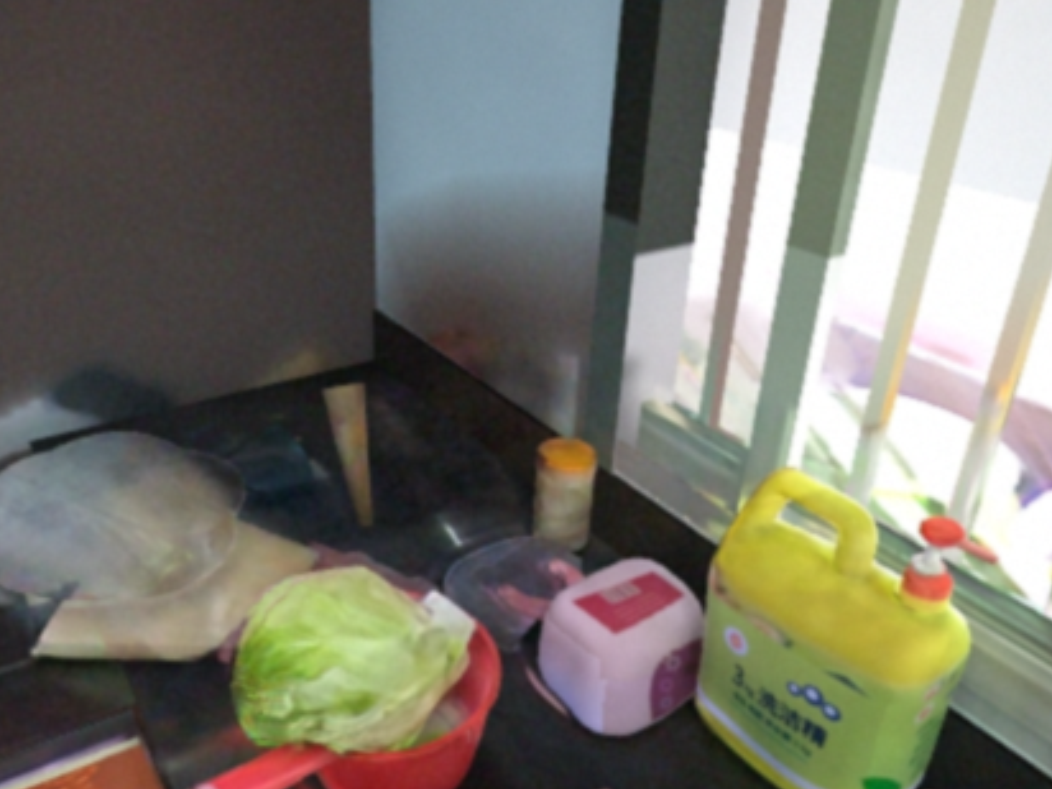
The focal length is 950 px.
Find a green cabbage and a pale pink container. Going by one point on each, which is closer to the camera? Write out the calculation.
Green cabbage: pixel (323, 647), depth ~ 76.2 cm
Pale pink container: pixel (598, 647), depth ~ 89.0 cm
Comparison: 76.2 < 89.0
Answer: green cabbage
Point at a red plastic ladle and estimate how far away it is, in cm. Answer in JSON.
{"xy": [399, 782], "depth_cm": 77.2}
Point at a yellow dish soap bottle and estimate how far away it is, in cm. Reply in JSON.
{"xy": [782, 690], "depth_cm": 79.2}
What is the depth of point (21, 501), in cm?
110.4
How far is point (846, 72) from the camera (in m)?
0.757
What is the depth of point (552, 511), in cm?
113.3
